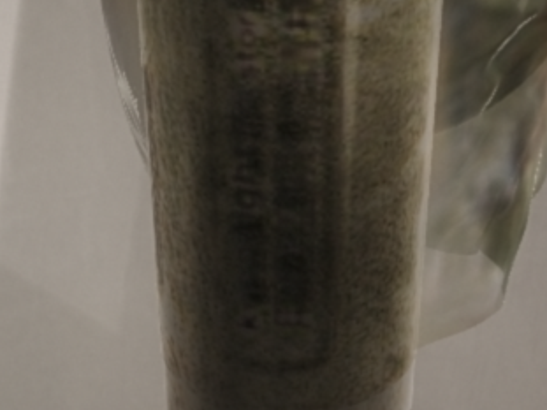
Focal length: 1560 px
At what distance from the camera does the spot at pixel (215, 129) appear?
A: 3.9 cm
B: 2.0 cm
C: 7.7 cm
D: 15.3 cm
C
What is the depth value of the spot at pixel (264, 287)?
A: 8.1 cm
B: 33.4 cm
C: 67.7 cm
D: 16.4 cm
A
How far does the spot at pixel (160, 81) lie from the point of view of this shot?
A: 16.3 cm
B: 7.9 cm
B
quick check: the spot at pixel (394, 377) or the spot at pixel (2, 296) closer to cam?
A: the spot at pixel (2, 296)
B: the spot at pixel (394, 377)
B
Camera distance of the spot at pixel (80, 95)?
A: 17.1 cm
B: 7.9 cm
A
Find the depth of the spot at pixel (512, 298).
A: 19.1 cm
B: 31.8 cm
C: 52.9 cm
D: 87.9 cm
A
